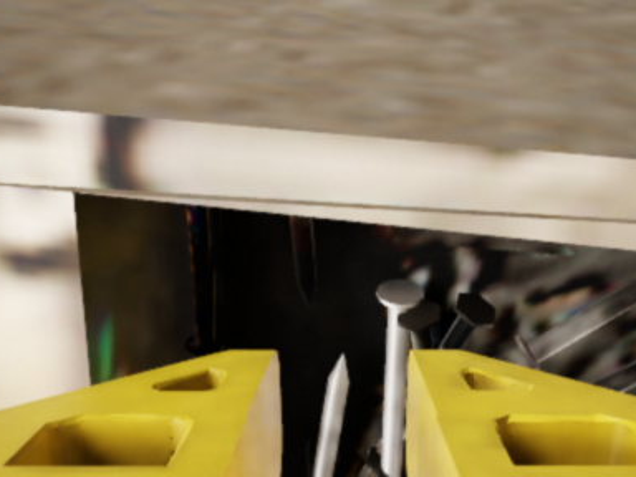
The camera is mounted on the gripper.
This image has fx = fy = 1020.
Question: Estimate the distance between the camera and the silver nail at (393, 426).
Answer: About 12.0 cm.

Question: how far away is the surface at (520, 391) from the camera in this shot
Answer: The surface at (520, 391) sits about 8.4 cm away.

Question: Find the distance between the surface at (365, 403) and the camera.
Answer: Estimated at 12.7 cm.

Question: Need to know the nearer one: the surface at (597, 176) or the surface at (631, 360).
Answer: The surface at (597, 176) is nearer the lens.

